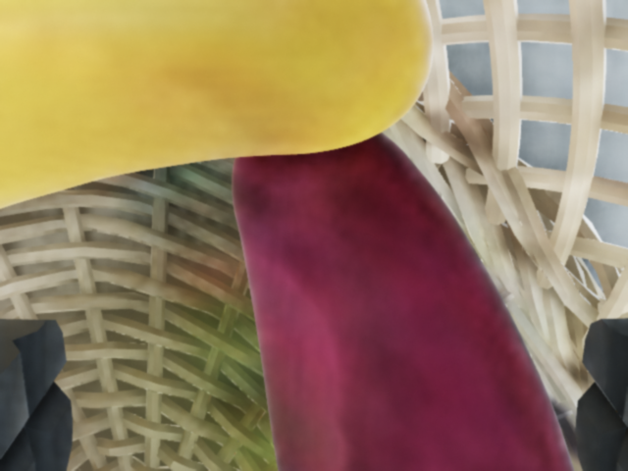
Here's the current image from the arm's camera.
(1) Tell me how far into the scene point [468, 324] sits, measured from the camera.
1) 186 millimeters
2) 104 millimeters
Solution: 2
(2) How far away does point [497, 347] sit from the point where this was shot?
1) 106 millimeters
2) 59 millimeters
Solution: 1
(3) For this image, determine the depth of point [387, 298].
1) 51 millimeters
2) 386 millimeters
3) 100 millimeters
4) 197 millimeters
Solution: 3
